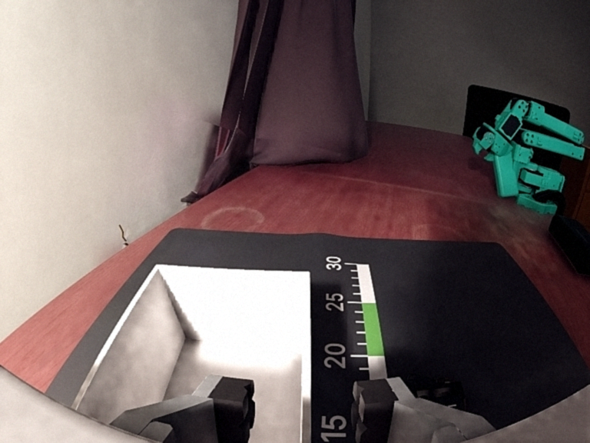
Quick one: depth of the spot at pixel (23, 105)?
That's 142 mm.

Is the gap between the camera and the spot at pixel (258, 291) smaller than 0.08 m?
no

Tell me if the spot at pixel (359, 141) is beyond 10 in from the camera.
yes

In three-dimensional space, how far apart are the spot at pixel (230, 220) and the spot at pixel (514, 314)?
My estimate is 314 mm.

